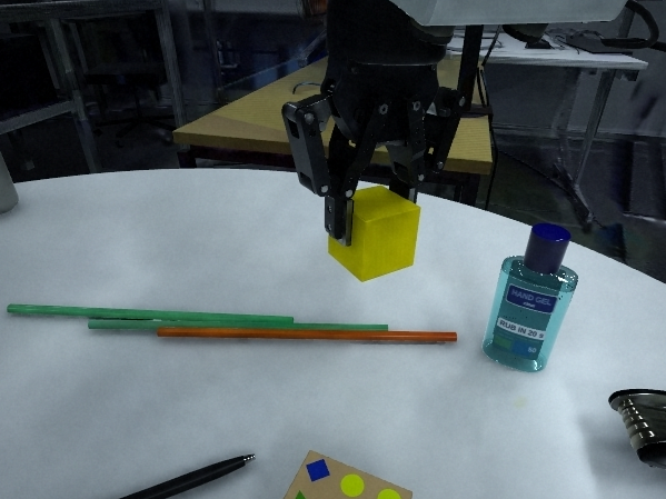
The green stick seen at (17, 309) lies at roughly 385 millimetres from the camera.
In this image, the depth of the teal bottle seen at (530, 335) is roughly 311 millimetres.
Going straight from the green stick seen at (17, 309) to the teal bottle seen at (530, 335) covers 423 millimetres.
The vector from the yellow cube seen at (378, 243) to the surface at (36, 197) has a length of 522 millimetres.
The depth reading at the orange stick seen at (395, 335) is 356 millimetres.
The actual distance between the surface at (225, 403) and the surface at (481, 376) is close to 190 millimetres.
